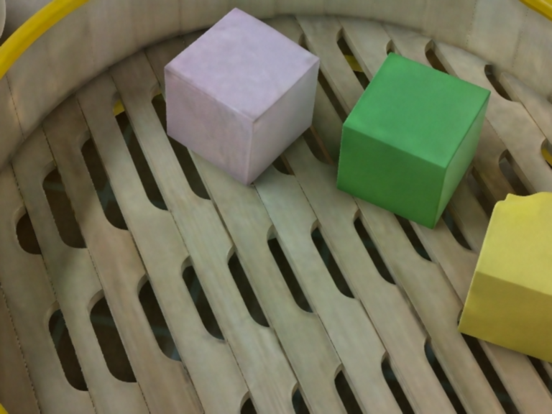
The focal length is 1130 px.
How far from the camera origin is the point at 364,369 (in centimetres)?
32.6

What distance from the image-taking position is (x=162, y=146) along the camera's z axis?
1.217ft

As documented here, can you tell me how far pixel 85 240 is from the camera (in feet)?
1.147

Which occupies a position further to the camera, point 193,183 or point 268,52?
point 193,183

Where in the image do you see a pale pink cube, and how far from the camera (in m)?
[215,84], 0.341 m

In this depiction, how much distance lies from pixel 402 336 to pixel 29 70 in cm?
14.3

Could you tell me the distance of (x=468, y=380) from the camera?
32.5cm

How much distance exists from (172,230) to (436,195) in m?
0.082

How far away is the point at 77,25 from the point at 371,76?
10.1 cm

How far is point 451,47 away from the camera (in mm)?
400

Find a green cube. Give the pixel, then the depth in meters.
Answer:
(429, 121), 0.336 meters

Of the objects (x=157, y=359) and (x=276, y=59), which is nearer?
(x=157, y=359)

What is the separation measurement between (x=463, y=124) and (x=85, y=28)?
0.127 metres

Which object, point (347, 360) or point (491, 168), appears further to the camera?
point (491, 168)

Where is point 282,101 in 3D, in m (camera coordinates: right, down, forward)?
(0.002, -0.032, 0.343)

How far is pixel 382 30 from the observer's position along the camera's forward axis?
1.323ft

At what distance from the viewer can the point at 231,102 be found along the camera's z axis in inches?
13.28

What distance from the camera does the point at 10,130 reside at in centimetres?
36.1

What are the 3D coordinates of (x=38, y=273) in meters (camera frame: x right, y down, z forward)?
(-0.072, 0.020, 0.342)
